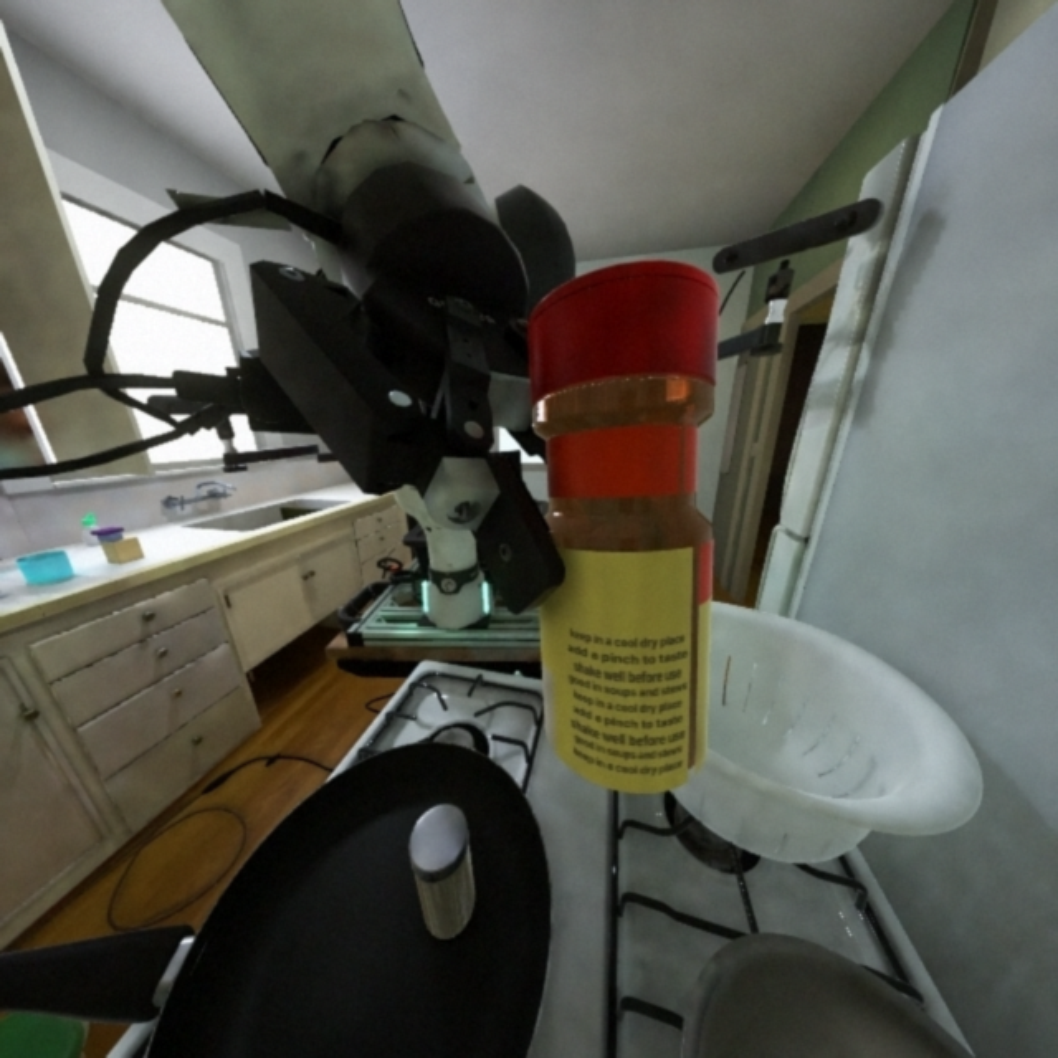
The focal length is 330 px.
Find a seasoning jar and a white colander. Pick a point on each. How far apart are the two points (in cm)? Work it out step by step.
Seasoning jar: at (655, 614), depth ≈ 6.8 cm
White colander: at (762, 800), depth ≈ 25.1 cm
Difference in the image plane ≈ 24.6 cm
Depth difference = 25.1 - 6.8 = 18.3 cm
Total distance = √(difference in the image plane² + depth difference²) = √(24.6² + 18.3²) = 30.7 cm
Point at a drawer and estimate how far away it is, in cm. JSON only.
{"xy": [53, 657], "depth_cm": 92.9}
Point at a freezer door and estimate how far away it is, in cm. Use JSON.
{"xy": [860, 271], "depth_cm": 43.5}
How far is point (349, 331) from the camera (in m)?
0.081
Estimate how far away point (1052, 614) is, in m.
0.238
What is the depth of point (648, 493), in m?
0.068
